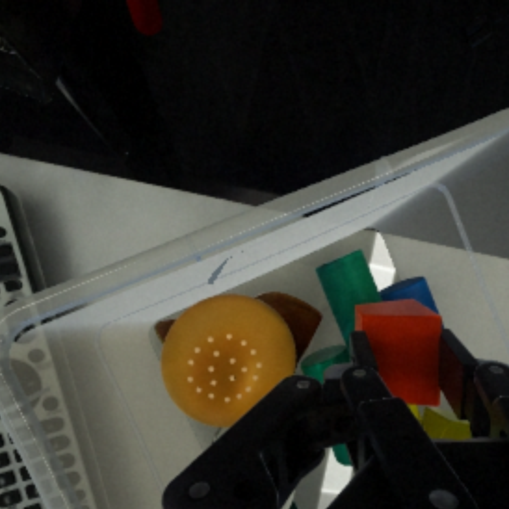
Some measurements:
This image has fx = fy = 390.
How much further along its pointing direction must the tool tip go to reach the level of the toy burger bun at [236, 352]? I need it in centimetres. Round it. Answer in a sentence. Moving straight along its axis, the tool tip reaches the level of the toy burger bun at [236, 352] after 2 centimetres.
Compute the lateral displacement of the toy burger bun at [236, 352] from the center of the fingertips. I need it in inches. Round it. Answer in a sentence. For the fingers to line up with the toy burger bun at [236, 352], the hand should shift 3 inches to the left.
